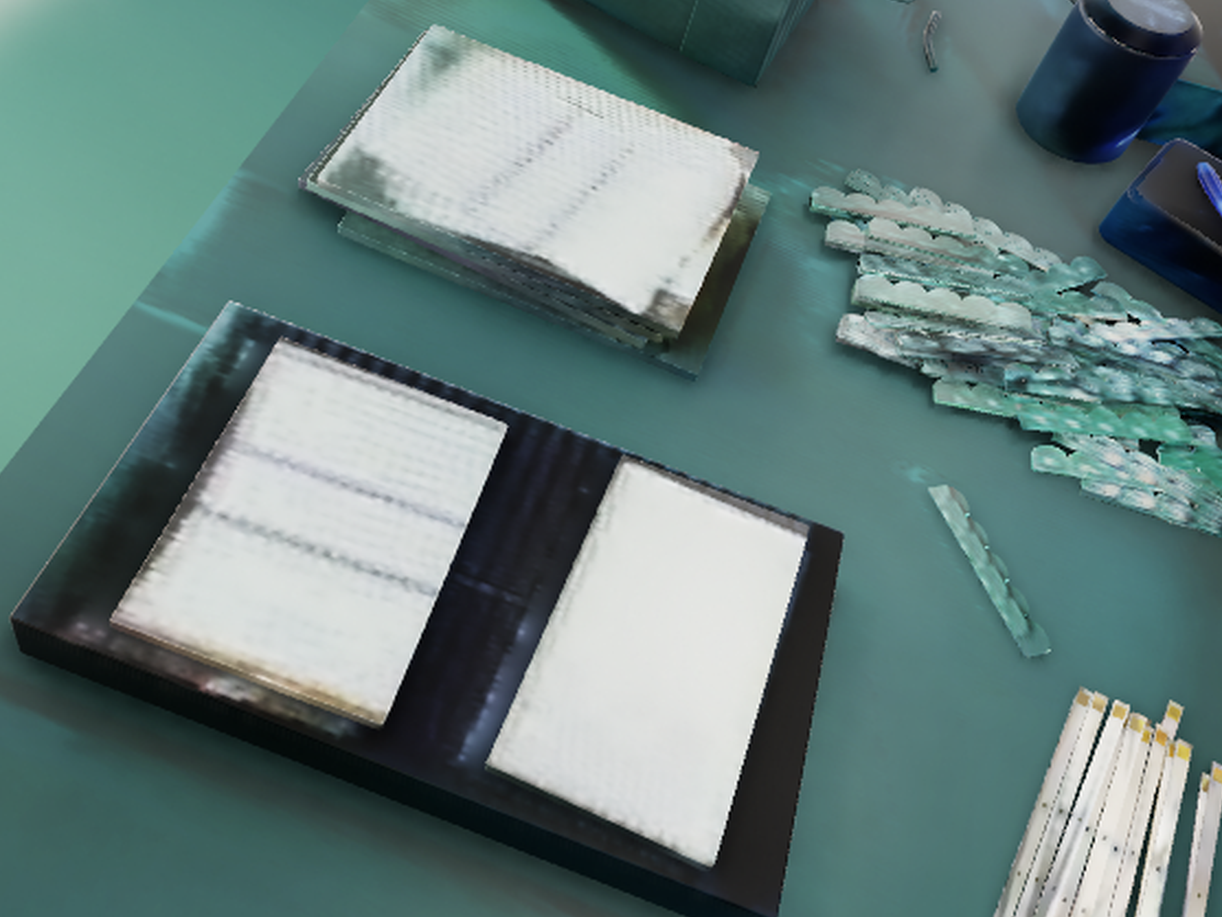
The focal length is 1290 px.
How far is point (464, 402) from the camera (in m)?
0.816
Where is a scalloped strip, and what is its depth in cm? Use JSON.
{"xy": [1043, 380], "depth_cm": 92.7}
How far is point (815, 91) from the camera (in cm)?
111.2
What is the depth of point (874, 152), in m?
1.077
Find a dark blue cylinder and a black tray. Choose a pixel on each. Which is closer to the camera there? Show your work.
Dark blue cylinder: pixel (1137, 64), depth: about 102.2 cm
Black tray: pixel (444, 749), depth: about 68.5 cm
Depths: 68.5 < 102.2
Answer: black tray
